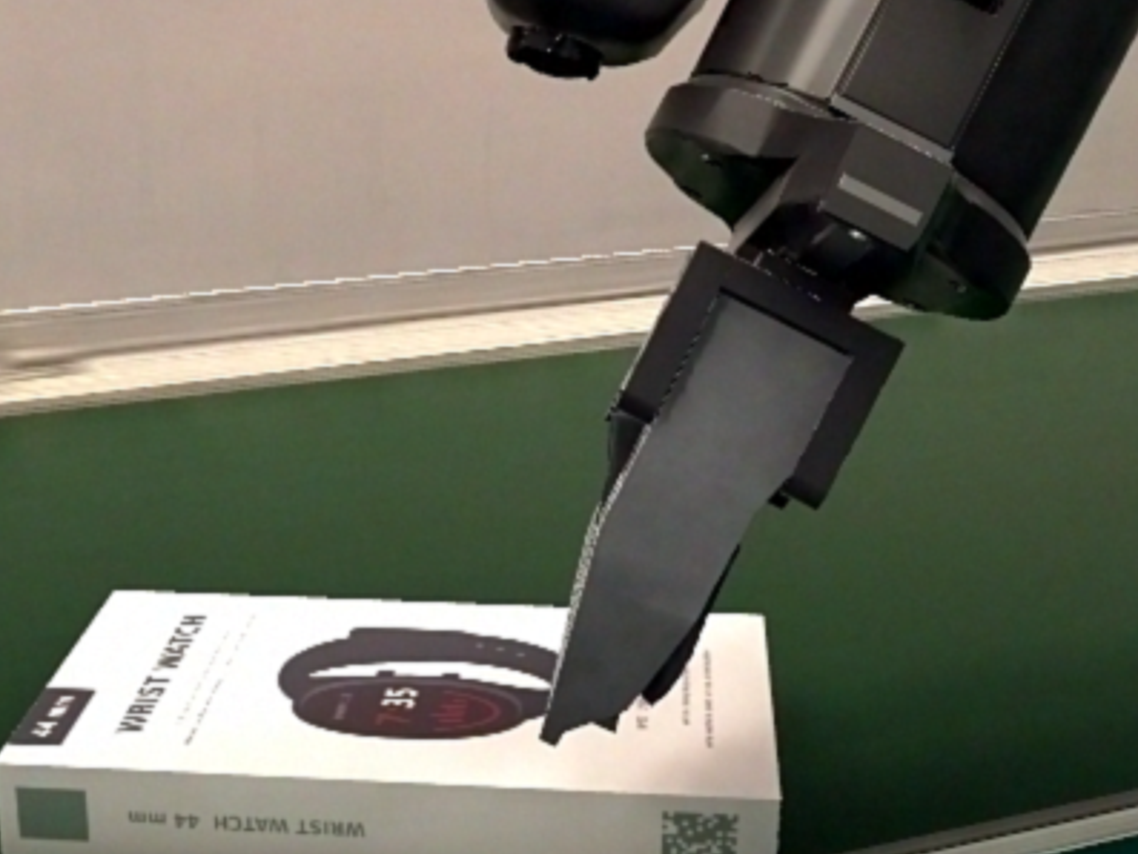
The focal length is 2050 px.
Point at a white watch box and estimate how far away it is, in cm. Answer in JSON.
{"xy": [239, 772], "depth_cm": 42.1}
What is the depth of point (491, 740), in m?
0.43
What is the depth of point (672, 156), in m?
0.38
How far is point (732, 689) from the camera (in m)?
0.46
